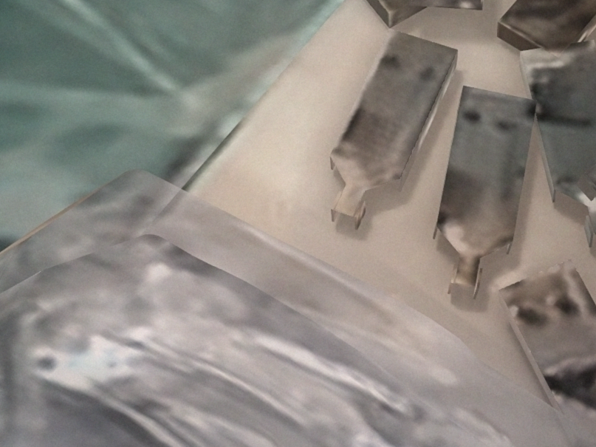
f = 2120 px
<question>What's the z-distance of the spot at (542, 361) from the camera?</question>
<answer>About 12.4 inches from the camera.</answer>
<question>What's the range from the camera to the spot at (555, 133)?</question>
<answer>The spot at (555, 133) sits about 13.3 inches away.</answer>
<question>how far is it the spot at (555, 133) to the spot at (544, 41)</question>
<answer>Roughly 0.7 inches.</answer>
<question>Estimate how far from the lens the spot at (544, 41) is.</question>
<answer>The camera is 13.7 inches from the spot at (544, 41).</answer>
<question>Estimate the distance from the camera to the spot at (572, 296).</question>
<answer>About 12.6 inches.</answer>
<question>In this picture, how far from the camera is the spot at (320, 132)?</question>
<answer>Roughly 13.7 inches from the viewpoint.</answer>
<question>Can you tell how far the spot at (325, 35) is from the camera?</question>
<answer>About 14.1 inches from the camera.</answer>
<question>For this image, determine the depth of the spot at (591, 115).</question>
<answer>Estimated at 13.4 inches.</answer>
